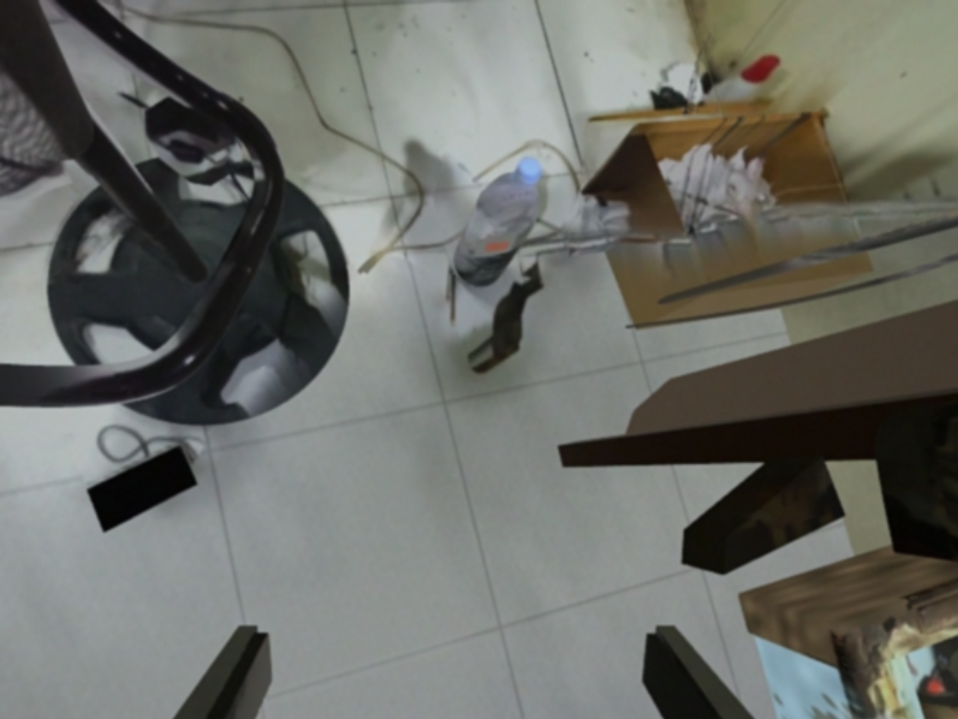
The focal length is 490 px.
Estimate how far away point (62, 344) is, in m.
0.742
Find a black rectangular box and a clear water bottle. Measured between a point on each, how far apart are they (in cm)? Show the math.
Black rectangular box: at (126, 500), depth: about 73.3 cm
Clear water bottle: at (511, 210), depth: about 64.8 cm
Difference in the image plane: about 69.6 cm
Depth difference = 73.3 - 64.8 = 8.5 cm
Total distance = sqrt(difference in the image plane^2 + depth difference^2) = sqrt(69.6^2 + 8.5^2) = 70.1 cm
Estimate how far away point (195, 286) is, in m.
0.748
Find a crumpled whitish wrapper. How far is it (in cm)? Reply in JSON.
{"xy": [593, 222], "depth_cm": 89.5}
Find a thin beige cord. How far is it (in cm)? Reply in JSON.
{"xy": [394, 242], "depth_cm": 85.7}
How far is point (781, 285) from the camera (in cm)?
76.9
